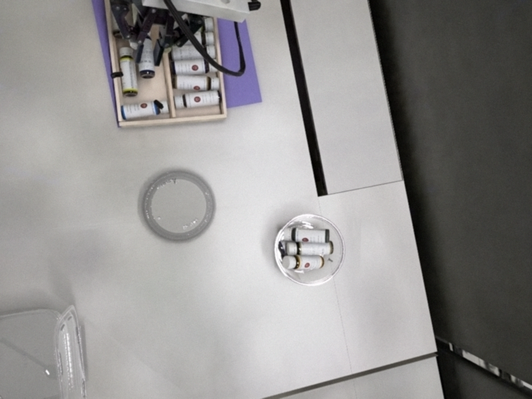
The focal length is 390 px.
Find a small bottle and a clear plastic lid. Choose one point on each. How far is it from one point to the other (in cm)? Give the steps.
Small bottle: pixel (128, 62), depth ~ 65.9 cm
Clear plastic lid: pixel (176, 212), depth ~ 68.5 cm
Gap in the image plane ~ 26.3 cm
Depth gap = 68.5 - 65.9 = 2.6 cm
Distance = sqrt(gap in the image plane**2 + depth gap**2) = sqrt(26.3**2 + 2.6**2) = 26.4 cm
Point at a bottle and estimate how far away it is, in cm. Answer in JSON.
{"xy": [303, 263], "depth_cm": 66.6}
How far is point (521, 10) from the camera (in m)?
0.473
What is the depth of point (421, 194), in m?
0.763
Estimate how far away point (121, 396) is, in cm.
66.3
